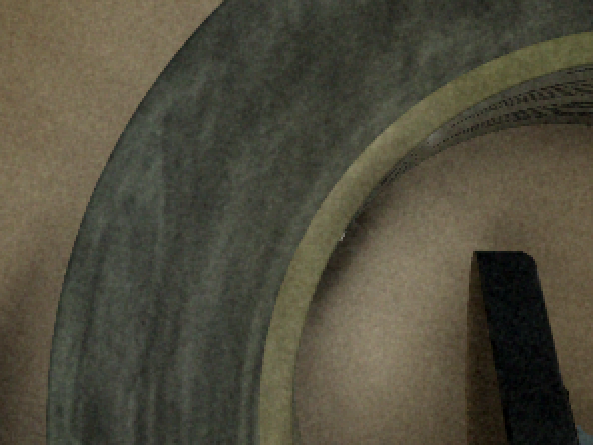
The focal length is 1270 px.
Between the surface at (245, 375) and the surface at (33, 39), how much farther out is the latter?
Roughly 5.3 cm
Tell me how far it is between the surface at (159, 157) and the surface at (451, 75).
Roughly 3.2 cm
Report the depth value at the surface at (451, 75).
Roughly 13.5 cm
